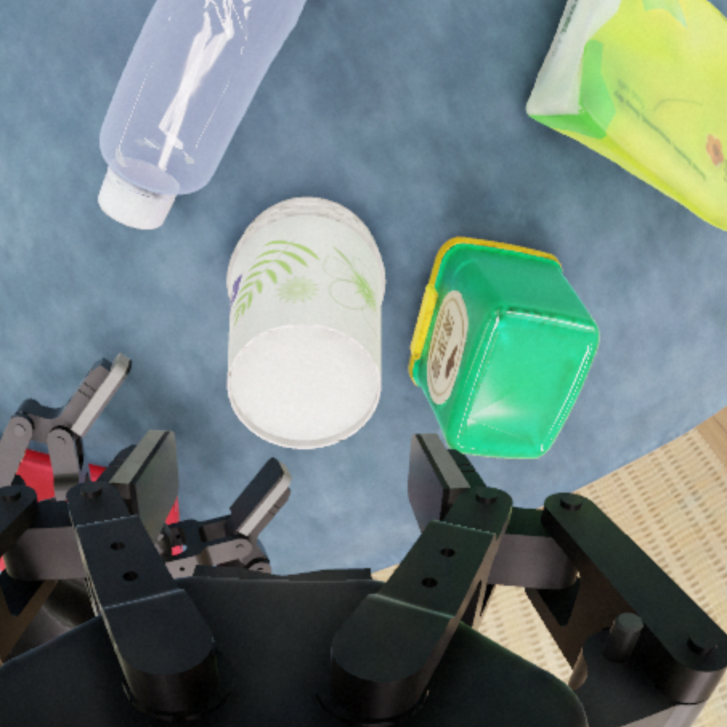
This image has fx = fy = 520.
Prompt: How far is the translucent plastic bottle at (190,82) to the green box at (503,337)? Measure in millimetres. Answer in JSON.
Response: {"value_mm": 156}

Prompt: Give the depth of the green box at (503,337) relative to the camera. Measure in millimetres. Answer in JSON.
Response: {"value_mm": 210}

Prompt: Give me the range from the camera to the translucent plastic bottle at (190,82). Measure in millimetres. Answer in JSON.
Response: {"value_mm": 157}

Prompt: Where along the depth axis is pixel (55,350), counting from the camera? Measure in millimetres. Answer in JSON.
Response: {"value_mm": 273}

Prompt: Which is the more faraway one, pixel (560,215) or pixel (344,47)? Answer in JSON.
Response: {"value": "pixel (560,215)"}

Prompt: Please tell me the depth of pixel (695,34) as seen from the camera. Measure in millimetres. Answer in JSON.
Response: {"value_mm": 167}

